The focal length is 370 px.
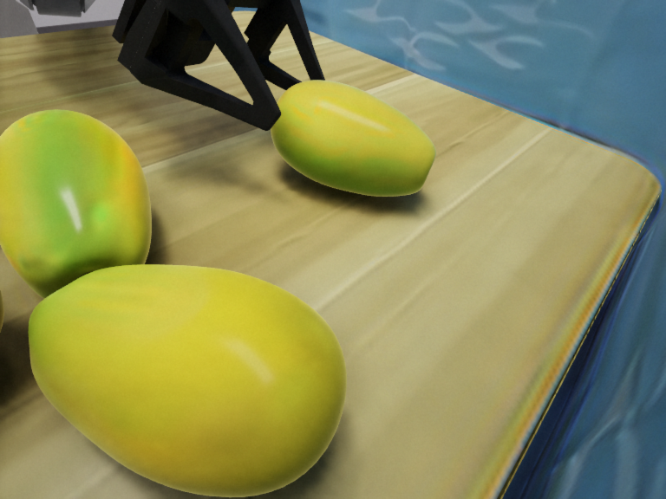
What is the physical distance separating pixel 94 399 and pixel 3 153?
124mm

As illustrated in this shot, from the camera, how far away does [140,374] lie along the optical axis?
0.313ft

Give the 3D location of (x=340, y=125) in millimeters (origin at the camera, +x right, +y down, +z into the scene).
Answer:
(4, -74, 222)

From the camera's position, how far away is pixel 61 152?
0.16 metres

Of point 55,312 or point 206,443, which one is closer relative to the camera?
point 206,443

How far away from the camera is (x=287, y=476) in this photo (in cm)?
10.0

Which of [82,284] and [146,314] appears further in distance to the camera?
[82,284]

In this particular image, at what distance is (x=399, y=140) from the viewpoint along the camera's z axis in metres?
0.23

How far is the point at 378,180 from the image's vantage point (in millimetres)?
234

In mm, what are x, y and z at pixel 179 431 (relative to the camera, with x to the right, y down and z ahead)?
(-38, 45, 92)

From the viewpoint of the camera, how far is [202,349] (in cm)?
9.6

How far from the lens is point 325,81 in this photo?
238 mm

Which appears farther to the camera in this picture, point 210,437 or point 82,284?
point 82,284

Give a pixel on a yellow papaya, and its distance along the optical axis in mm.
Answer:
(325, 140), 225 mm

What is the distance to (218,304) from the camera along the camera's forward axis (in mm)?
105

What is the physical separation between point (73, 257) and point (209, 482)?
0.322ft

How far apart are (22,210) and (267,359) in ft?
0.39

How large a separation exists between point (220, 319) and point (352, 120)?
0.16 metres
